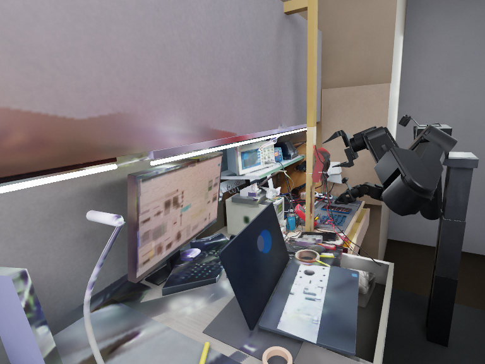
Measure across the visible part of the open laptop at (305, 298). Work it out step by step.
True size ≈ 25.0 cm
Edge pixels: (276, 289), (357, 314)
Apparent size = sqrt((357 - 276)^2 + (314 - 289)^2) = 85 px
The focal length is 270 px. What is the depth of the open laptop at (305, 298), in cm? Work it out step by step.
Depth = focal length * true size / apparent size = 270 * 25.0 / 85 = 79.4 cm
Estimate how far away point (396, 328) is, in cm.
137.9
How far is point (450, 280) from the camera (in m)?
1.187
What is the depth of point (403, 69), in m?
2.447
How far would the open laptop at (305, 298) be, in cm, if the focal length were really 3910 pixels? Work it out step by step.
Depth = focal length * true size / apparent size = 3910 * 25.0 / 85 = 1150.0 cm
